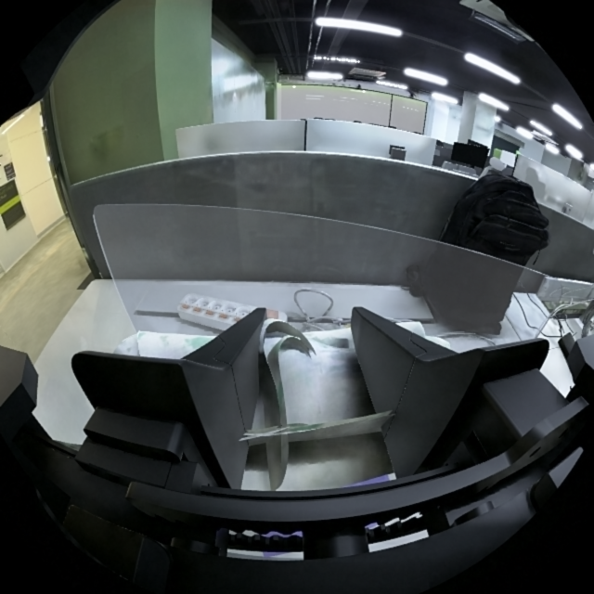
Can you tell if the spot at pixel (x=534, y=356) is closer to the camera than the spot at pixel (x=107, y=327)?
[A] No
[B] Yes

B

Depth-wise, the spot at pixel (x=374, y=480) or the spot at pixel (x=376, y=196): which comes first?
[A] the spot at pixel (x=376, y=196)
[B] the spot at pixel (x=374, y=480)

B

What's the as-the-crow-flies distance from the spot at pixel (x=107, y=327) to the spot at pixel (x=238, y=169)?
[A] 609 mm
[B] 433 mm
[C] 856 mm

A

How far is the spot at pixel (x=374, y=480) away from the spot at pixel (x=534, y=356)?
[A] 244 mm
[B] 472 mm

B

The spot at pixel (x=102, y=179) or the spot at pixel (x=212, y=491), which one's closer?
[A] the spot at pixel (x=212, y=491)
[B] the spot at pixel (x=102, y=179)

A

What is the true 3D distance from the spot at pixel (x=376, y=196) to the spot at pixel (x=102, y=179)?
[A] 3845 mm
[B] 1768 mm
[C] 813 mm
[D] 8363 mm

C

